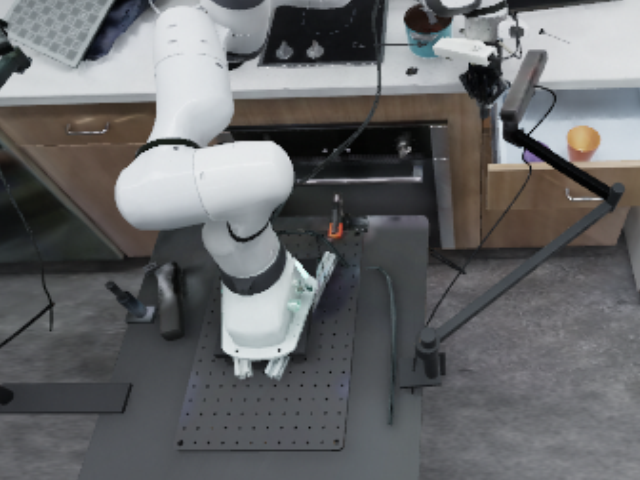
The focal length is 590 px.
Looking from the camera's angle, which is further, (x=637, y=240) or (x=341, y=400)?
(x=637, y=240)

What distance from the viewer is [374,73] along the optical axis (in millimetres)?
1365

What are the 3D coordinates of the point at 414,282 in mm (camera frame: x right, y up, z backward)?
(202, -88, -1202)

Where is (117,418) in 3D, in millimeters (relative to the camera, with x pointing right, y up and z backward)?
(-355, -328, -1202)

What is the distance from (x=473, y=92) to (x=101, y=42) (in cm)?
91.4

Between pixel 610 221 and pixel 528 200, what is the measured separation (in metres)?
0.619

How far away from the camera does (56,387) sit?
1.251 meters

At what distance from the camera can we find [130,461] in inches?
45.33

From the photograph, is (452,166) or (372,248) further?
(452,166)

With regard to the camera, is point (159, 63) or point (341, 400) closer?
point (159, 63)

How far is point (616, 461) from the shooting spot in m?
1.577

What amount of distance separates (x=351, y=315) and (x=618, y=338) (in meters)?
1.076

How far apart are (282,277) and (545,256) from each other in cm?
47.8

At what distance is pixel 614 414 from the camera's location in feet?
5.391

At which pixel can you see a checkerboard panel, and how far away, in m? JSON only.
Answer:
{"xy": [69, 21], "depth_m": 1.597}

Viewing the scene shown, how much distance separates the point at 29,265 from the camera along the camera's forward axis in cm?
244.3

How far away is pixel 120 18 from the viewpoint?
5.152 ft

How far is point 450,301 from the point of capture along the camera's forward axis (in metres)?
1.964
